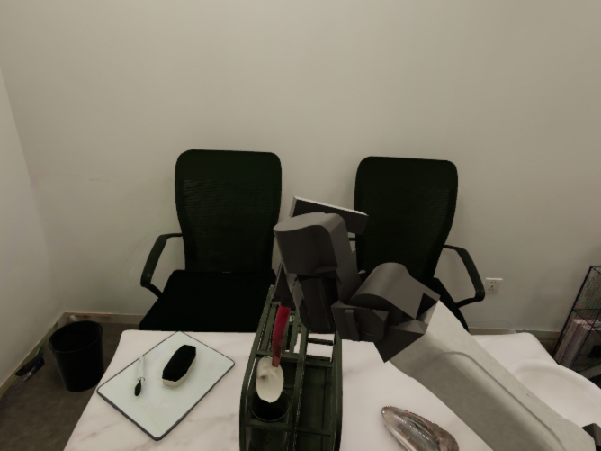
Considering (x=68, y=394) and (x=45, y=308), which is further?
(x=45, y=308)

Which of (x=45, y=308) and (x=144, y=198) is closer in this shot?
(x=144, y=198)

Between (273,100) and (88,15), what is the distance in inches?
30.80

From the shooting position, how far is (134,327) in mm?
2082

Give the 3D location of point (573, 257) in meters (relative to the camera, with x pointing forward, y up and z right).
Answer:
(1.941, -0.165, 1.433)

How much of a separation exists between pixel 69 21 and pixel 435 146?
160.8 cm

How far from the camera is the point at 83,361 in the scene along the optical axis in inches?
63.56

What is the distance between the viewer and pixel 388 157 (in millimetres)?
1665

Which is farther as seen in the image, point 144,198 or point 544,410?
point 144,198

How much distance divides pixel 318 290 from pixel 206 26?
57.13 inches

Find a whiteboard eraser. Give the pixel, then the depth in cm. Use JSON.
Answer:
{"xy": [184, 358], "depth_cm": 94.5}

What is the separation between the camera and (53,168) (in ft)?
5.65

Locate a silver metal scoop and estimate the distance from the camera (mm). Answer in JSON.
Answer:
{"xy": [416, 431], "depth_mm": 833}

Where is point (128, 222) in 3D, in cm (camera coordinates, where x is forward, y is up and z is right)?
(184.2, 1.4, -85.8)

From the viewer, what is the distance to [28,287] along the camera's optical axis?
5.802 ft

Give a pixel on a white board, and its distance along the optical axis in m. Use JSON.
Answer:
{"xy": [155, 408], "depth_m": 0.842}

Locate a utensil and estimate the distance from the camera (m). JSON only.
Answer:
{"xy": [274, 381], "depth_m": 0.616}

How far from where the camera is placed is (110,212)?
1.82 meters

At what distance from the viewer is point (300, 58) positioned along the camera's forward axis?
60.04 inches

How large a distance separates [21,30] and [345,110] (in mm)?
1344

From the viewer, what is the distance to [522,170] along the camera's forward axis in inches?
68.40
